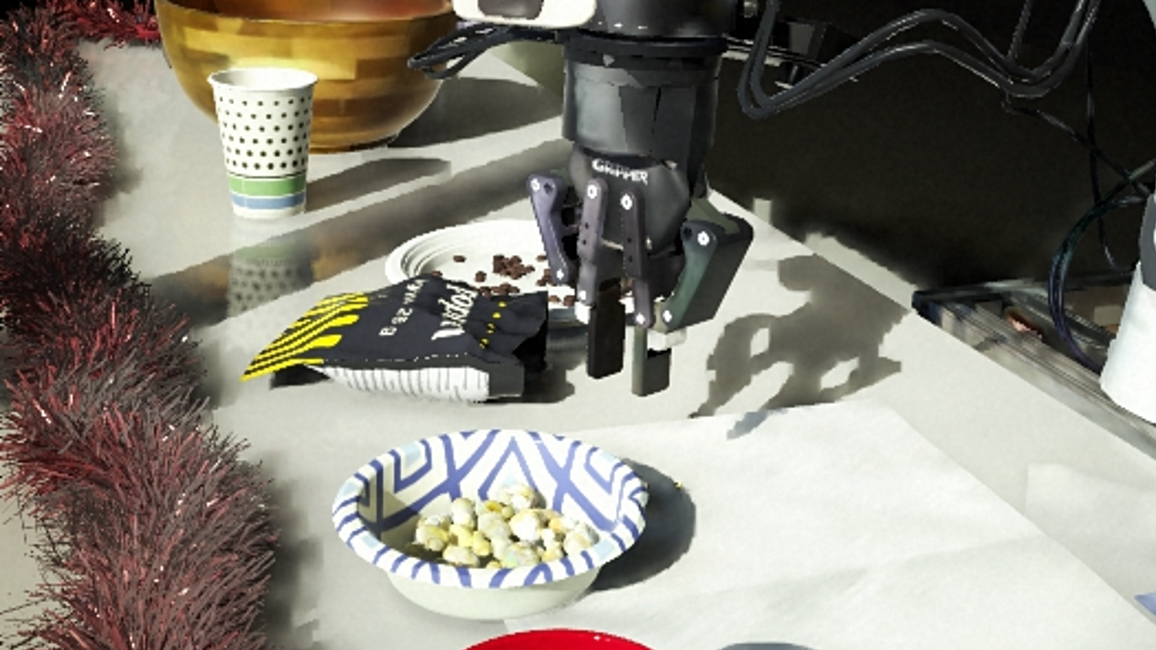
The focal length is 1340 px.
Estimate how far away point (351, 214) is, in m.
1.170
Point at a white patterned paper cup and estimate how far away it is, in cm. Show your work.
Position in the image: (278, 122)
Opposite edges: (263, 68), (263, 217)
Span in the image = 217 − 68 = 149 px
Real span ≈ 13.5 cm
Depth = focal length × real span / span in the image = 1340 × 13.5 / 149 = 121.4 cm
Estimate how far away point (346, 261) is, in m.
1.054
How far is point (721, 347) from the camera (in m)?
0.933
